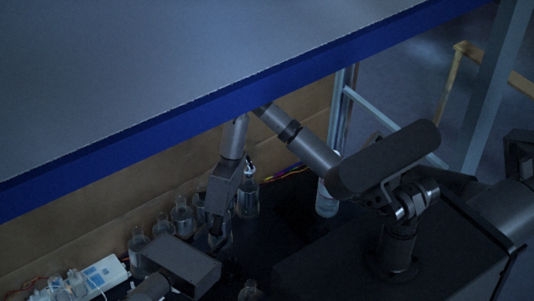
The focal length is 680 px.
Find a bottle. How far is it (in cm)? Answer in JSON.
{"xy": [245, 200], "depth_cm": 176.0}
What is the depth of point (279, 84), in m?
0.989
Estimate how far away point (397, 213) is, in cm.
77.9
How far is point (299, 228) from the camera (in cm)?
178.4
